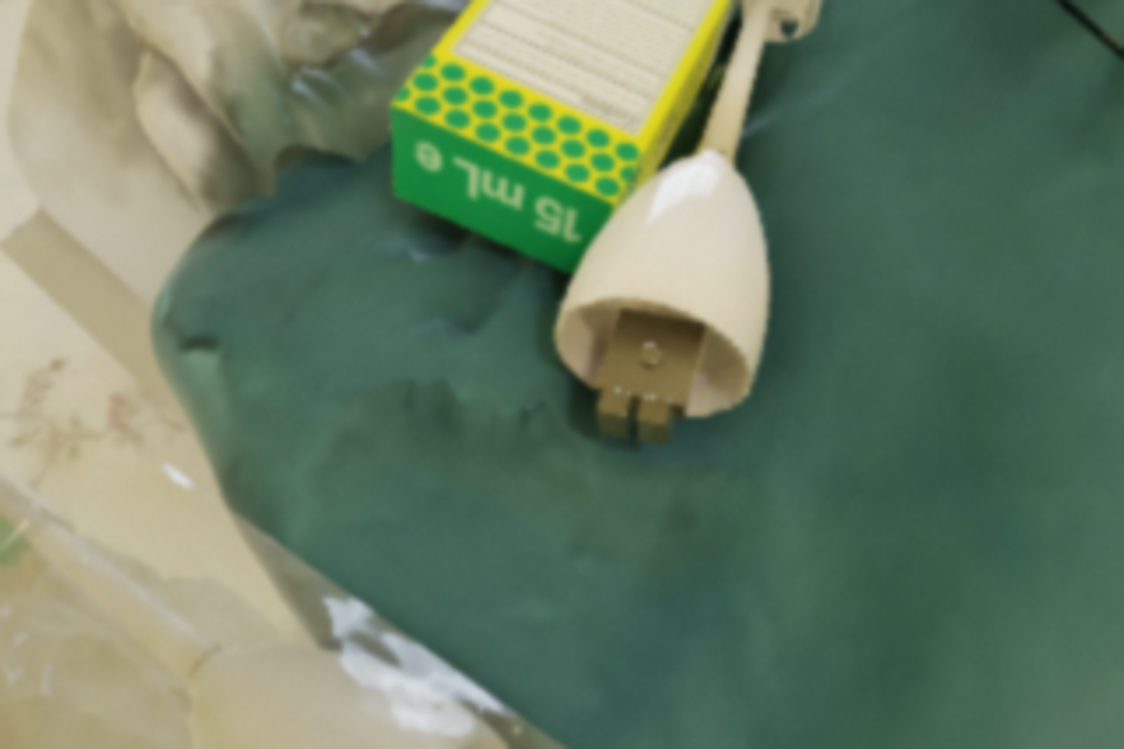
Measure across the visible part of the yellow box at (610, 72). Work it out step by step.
Real size: about 4.9 cm
Edges: (471, 3), (687, 111)
Size in the image = sqrt((687 - 471)^2 + (111 - 3)^2) = 241 px
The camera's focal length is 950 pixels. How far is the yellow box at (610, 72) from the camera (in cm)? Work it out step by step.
Depth = focal length * real size / size in the image = 950 * 4.9 / 241 = 19.3 cm
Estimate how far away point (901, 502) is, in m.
0.165
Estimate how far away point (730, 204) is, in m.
0.172
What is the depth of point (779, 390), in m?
0.179
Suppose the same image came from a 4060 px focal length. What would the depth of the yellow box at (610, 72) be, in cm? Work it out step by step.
Depth = focal length * real size / size in the image = 4060 * 4.9 / 241 = 82.5 cm
